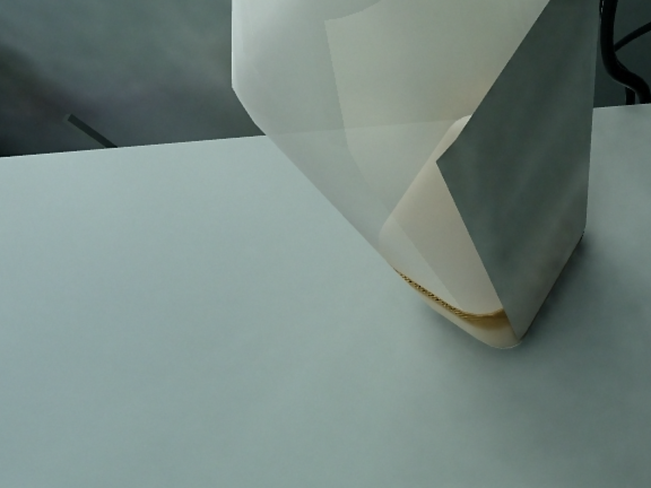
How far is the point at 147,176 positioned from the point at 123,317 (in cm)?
14.9

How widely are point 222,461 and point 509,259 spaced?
21.0 centimetres

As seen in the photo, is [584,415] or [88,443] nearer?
[584,415]

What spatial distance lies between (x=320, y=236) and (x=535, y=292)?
155 mm

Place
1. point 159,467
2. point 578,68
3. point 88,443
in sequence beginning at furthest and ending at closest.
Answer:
1. point 88,443
2. point 159,467
3. point 578,68

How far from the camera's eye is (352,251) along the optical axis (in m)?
0.27

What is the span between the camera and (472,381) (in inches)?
8.05

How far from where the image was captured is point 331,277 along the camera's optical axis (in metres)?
0.27

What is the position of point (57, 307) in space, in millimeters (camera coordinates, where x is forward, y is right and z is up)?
(399, -239, -57)

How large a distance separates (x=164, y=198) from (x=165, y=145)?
0.239 ft

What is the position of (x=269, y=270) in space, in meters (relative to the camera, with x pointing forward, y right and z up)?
(0.300, -0.039, -0.019)

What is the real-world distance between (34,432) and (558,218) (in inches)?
15.37

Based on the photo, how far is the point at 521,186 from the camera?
0.357 ft

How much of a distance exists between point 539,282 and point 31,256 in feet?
1.61

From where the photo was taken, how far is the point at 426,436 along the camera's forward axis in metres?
0.20

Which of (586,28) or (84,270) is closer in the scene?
(586,28)

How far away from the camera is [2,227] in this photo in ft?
1.72

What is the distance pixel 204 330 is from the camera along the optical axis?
304 mm

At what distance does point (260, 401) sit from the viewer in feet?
0.84

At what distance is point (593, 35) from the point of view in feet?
0.34

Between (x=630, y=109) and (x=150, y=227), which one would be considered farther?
(x=150, y=227)

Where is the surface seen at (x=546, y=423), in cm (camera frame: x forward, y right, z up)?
(18.2, 10.0, -8.1)

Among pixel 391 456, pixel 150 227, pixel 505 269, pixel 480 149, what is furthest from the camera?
pixel 150 227
